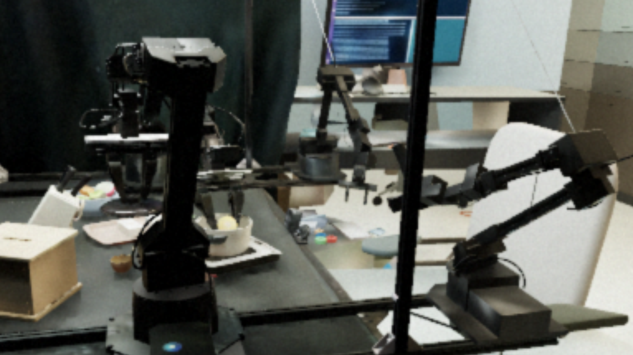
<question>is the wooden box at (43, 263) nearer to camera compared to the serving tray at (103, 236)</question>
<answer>Yes</answer>
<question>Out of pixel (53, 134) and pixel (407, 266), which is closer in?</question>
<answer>Pixel (407, 266)</answer>
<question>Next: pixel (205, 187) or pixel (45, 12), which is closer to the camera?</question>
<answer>Pixel (205, 187)</answer>
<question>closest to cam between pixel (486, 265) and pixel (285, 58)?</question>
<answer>Pixel (486, 265)</answer>
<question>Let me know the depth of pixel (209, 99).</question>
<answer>Approximately 1.99 metres</answer>
